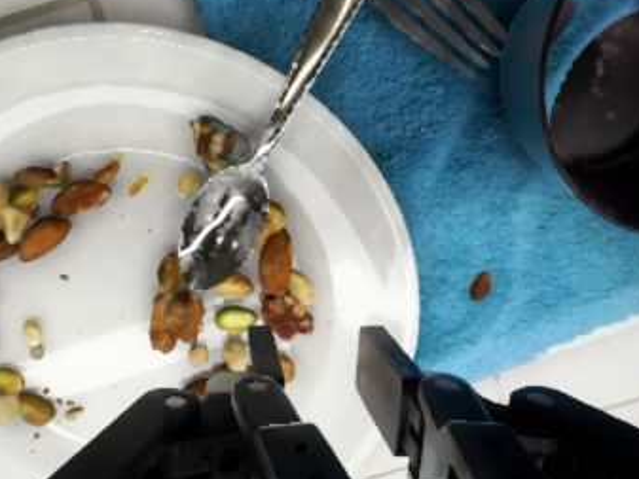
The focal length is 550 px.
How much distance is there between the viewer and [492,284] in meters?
0.234

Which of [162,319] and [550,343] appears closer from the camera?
[162,319]

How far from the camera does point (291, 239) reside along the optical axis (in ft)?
0.671

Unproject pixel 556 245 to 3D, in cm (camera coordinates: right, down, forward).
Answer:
(9.2, 0.3, 23.7)

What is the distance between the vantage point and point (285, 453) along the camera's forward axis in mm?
90

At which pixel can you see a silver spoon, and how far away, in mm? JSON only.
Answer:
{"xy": [232, 197], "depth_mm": 196}

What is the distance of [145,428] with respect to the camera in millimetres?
100

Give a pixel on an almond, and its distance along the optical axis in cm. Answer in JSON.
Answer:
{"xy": [46, 235], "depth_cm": 18.6}

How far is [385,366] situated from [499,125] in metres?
0.111

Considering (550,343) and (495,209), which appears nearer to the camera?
(495,209)

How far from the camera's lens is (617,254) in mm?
244

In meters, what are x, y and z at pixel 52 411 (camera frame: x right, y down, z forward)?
(-0.106, 0.069, 0.203)

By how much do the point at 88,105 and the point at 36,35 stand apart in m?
0.026

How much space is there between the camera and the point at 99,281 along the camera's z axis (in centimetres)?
20.0

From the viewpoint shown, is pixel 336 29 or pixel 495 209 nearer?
pixel 336 29

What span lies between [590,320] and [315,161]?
14.0cm

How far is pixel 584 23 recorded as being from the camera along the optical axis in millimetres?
214

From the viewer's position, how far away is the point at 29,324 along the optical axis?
19.4 cm

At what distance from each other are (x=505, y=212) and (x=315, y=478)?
0.539 ft
